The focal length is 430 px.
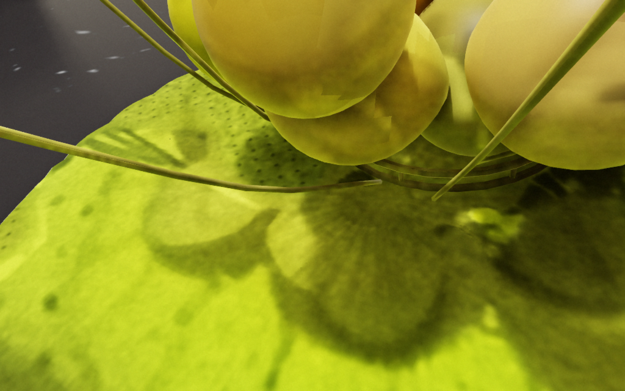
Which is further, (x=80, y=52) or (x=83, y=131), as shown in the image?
(x=80, y=52)

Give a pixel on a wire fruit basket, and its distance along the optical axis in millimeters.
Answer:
(577, 51), 42 millimeters

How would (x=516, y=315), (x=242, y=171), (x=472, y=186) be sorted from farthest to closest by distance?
1. (x=242, y=171)
2. (x=472, y=186)
3. (x=516, y=315)

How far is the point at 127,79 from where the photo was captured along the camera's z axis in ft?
0.88

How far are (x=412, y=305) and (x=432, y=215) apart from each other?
36mm

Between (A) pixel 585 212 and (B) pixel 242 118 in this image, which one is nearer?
(A) pixel 585 212

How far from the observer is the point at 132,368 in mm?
126

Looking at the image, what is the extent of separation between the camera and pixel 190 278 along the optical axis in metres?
0.15

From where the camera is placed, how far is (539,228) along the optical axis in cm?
13.8

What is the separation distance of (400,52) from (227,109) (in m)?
0.16

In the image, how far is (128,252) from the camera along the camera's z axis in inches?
6.31

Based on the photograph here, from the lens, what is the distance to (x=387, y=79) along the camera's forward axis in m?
0.10

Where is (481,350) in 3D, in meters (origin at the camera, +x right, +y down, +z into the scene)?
(0.045, 0.041, 0.114)

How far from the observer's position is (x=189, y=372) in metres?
0.12

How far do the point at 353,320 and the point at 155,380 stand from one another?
0.06 m

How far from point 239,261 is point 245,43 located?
95mm

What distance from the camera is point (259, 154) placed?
18.9 centimetres

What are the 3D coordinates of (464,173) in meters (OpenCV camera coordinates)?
(0.044, -0.006, 0.124)
